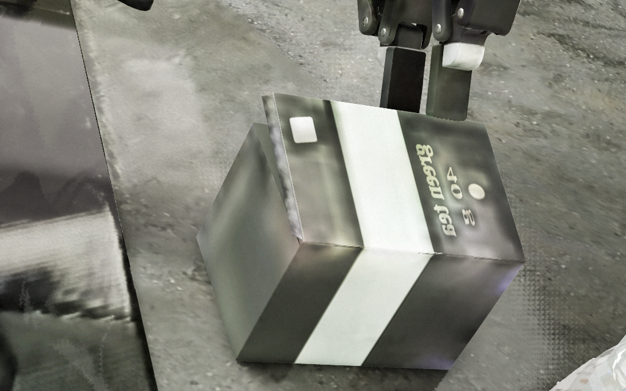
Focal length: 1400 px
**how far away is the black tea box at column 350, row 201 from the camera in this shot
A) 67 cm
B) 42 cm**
A) 67 cm

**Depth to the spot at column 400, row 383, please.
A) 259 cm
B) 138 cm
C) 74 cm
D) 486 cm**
C) 74 cm

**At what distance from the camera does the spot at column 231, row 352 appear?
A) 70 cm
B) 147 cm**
A) 70 cm

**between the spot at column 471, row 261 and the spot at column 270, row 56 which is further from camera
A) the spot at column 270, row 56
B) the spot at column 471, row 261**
A) the spot at column 270, row 56

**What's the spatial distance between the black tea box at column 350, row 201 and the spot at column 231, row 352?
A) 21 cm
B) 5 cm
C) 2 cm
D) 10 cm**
D) 10 cm

